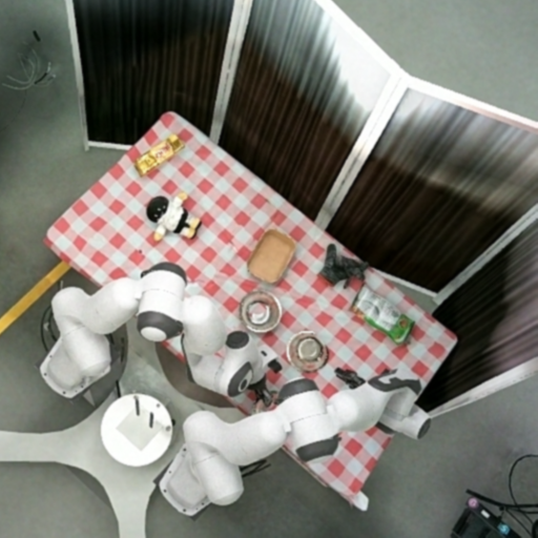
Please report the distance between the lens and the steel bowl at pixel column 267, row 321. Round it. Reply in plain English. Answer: The depth of the steel bowl at pixel column 267, row 321 is 3.6 meters.
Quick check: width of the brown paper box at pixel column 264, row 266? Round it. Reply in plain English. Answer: The real-world width of the brown paper box at pixel column 264, row 266 is close to 0.1 meters.
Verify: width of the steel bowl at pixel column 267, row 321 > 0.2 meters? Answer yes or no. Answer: No
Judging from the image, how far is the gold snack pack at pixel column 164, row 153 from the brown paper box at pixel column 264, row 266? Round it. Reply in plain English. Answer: Measured in 3D, the distance from the gold snack pack at pixel column 164, row 153 to the brown paper box at pixel column 264, row 266 is 0.5 meters.
